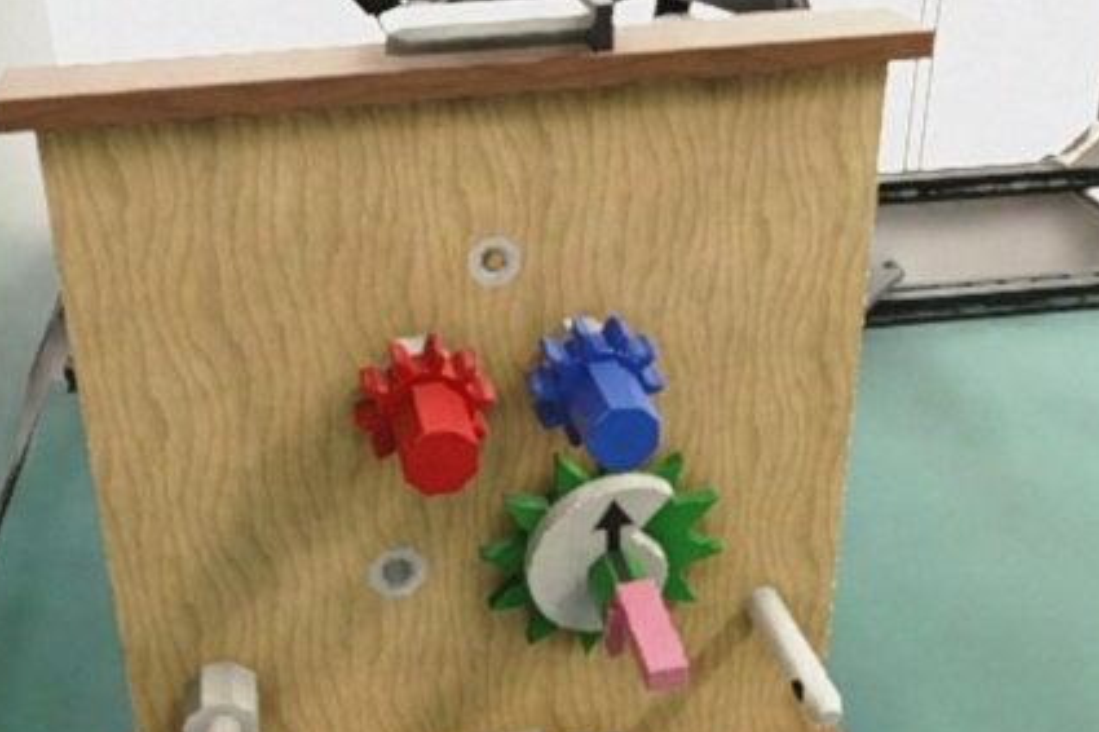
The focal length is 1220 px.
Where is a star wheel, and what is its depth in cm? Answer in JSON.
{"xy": [585, 544], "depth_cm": 33.1}
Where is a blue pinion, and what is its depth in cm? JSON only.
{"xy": [603, 391], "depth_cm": 28.7}
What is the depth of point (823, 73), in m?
0.308
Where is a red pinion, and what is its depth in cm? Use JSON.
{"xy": [446, 451], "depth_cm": 27.4}
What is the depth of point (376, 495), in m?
0.327
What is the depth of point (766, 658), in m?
0.380
